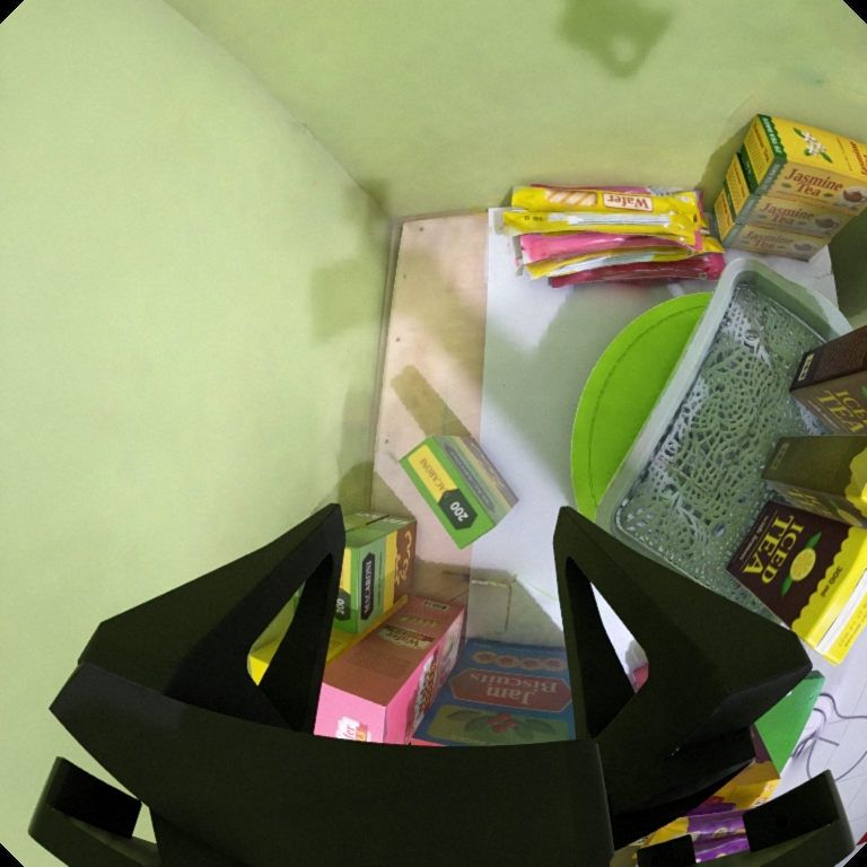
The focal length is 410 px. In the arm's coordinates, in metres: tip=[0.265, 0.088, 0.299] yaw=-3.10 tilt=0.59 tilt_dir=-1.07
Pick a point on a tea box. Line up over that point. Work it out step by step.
Tea box: at (741, 201)
Where the gripper would land: (537, 462)
Offset right in the image ≈ 0.231 m
Offset up in the image ≈ 0.263 m
Image right, in the arm's axes = (cos(yaw), sin(yaw)) = (cos(-3.10), sin(-3.10)) = (-0.999, -0.042)
Image up, in the arm's axes = (-sin(yaw), cos(yaw)) = (0.042, -0.999)
Move = offset right · image right + offset up · image up = 0.231 · (-0.999, -0.042) + 0.263 · (0.042, -0.999) = (-0.220, -0.272) m
New position = tip + move = (0.265, 0.088) + (-0.220, -0.272) = (0.045, -0.184) m
Length of the move = √((-0.220)² + (-0.272)²) = 0.350 m
Already lined up (within 0.02 m)? 0.350 ≥ 0.02, so no
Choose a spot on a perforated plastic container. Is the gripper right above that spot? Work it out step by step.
Perforated plastic container: at (754, 277)
Where the gripper would land: (537, 462)
Offset right in the image ≈ 0.187 m
Offset up in the image ≈ 0.146 m
Image right, in the arm's axes = (cos(yaw), sin(yaw)) = (cos(-3.10), sin(-3.10)) = (-0.999, -0.042)
Image up, in the arm's axes = (-sin(yaw), cos(yaw)) = (0.042, -0.999)
Move = offset right · image right + offset up · image up = 0.187 · (-0.999, -0.042) + 0.146 · (0.042, -0.999) = (-0.181, -0.154) m
New position = tip + move = (0.265, 0.088) + (-0.181, -0.154) = (0.084, -0.066) m
Length of the move = √((-0.181)² + (-0.154)²) = 0.238 m
Lined up (within 0.02 m)? 0.238 ≥ 0.02, so no
